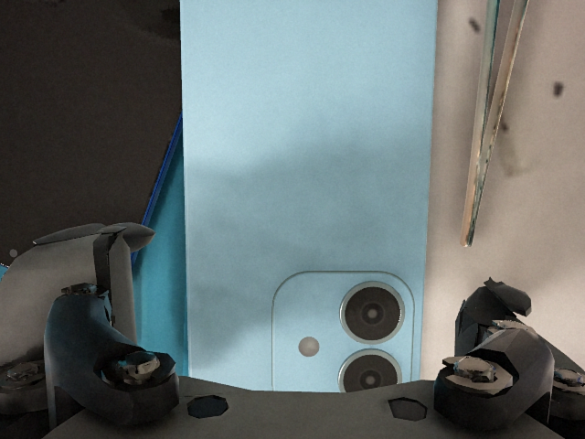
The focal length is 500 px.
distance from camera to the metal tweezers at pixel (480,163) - 14.7 cm
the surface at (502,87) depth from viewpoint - 14.5 cm
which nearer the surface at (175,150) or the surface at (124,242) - The surface at (124,242)
